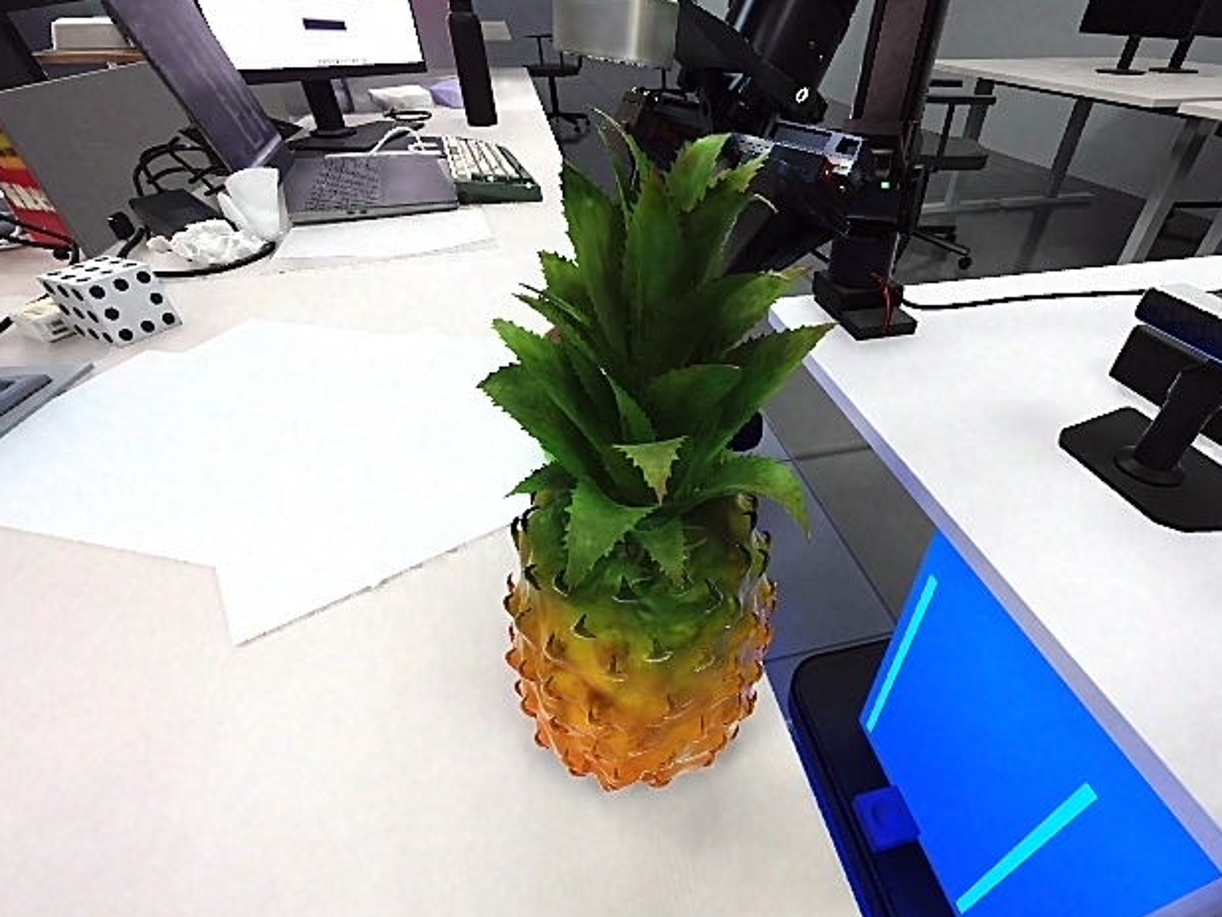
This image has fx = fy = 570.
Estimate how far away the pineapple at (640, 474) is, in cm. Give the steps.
Actual size ≈ 20.0 cm
Endpoints: (599, 782), (686, 142)
Size in pixels = √((686 − 599)² + (782 − 142)²) = 646 px
Depth = focal length × actual size ÷ size in pixels = 570 × 20.0 ÷ 646 = 17.6 cm
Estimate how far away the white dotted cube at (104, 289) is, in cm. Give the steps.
Actual size ≈ 8.3 cm
Endpoints: (92, 259), (127, 346)
Size in pixels = √((127 − 92)² + (346 − 259)²) = 94 px
Depth = focal length × actual size ÷ size in pixels = 570 × 8.3 ÷ 94 = 50.3 cm
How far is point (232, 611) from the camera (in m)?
0.299
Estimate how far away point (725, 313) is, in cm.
14.7
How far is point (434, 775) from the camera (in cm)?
23.9
